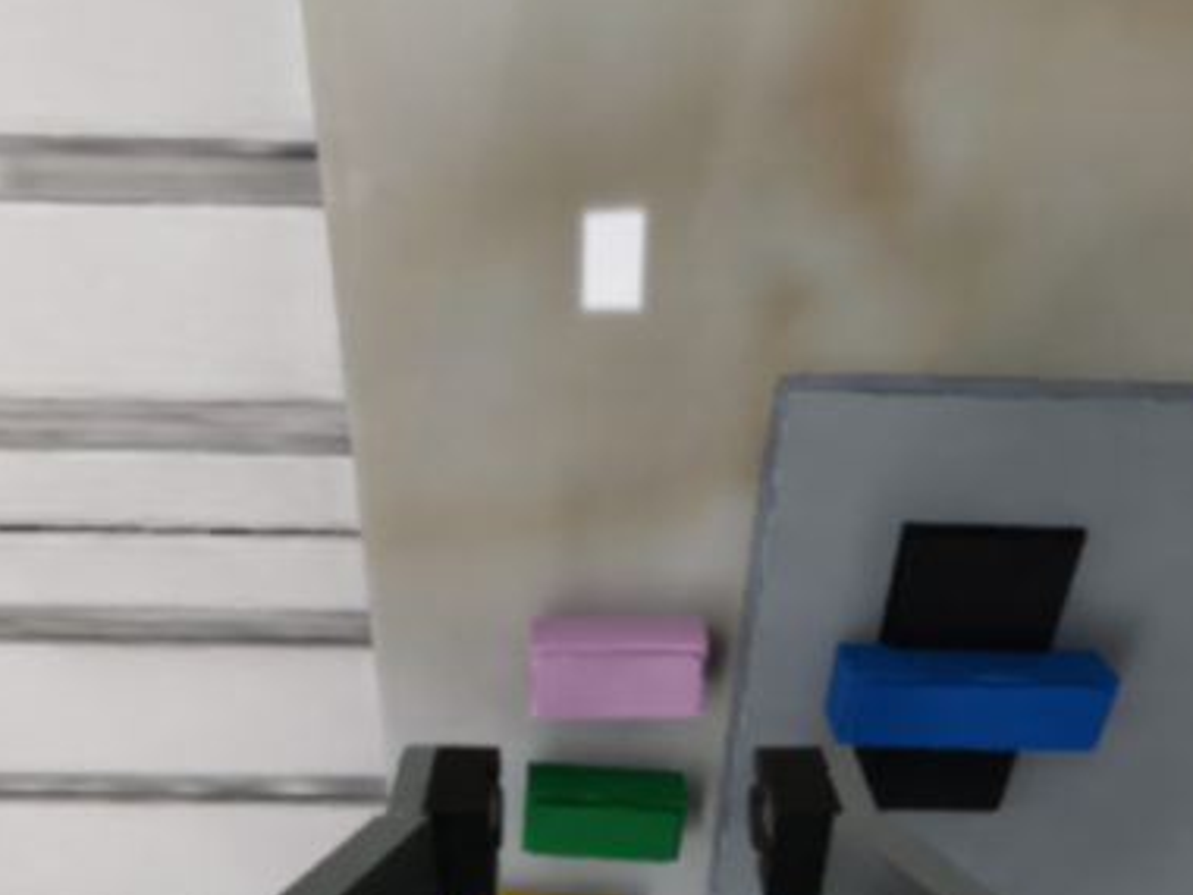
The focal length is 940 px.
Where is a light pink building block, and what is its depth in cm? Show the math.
Location: (657, 651)
Endpoints: (530, 668), (705, 668)
Size in the image = 705 - 530 = 175 px
True size ≈ 3.1 cm
Depth = focal length × true size / size in the image = 940 × 3.1 / 175 = 16.7 cm
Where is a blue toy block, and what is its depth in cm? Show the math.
Location: (933, 692)
Endpoints: (825, 695), (1114, 700)
Size in the image = √((1114 - 825)² + (700 - 695)²) = 289 px
True size ≈ 4.9 cm
Depth = focal length × true size / size in the image = 940 × 4.9 / 289 = 15.9 cm
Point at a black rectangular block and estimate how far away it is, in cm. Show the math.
Location: (930, 573)
Endpoints: (888, 584), (1070, 590)
Size in the image = √((1070 - 888)² + (590 - 584)²) = 182 px
True size ≈ 3.2 cm
Depth = focal length × true size / size in the image = 940 × 3.2 / 182 = 16.5 cm
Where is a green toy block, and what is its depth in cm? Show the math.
Location: (563, 821)
Endpoints: (524, 807), (683, 817)
Size in the image = √((683 - 524)² + (817 - 807)²) = 159 px
True size ≈ 3.1 cm
Depth = focal length × true size / size in the image = 940 × 3.1 / 159 = 18.3 cm
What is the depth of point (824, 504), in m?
0.161
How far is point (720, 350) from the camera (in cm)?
15.2
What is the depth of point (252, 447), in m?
0.162
